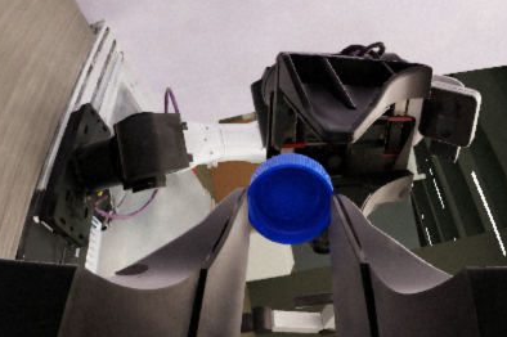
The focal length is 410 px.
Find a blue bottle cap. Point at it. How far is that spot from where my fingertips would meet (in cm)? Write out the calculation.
Where the fingertips would meet: pixel (289, 184), depth ≈ 14.1 cm
Blue bottle cap: pixel (296, 201), depth ≈ 15.1 cm
Ahead = object depth - fingertip depth = 15.1 - 14.1 = 1.0 cm
Right of the fingertips ≈ 0.3 cm
Down from the fingertips ≈ 0.6 cm
Straight-line distance = √(ahead² + right² + down²) = √(1.0² + 0.3² + 0.6²) = 1.2 cm
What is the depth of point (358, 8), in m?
0.68
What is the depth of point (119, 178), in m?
0.47
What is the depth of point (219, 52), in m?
0.73
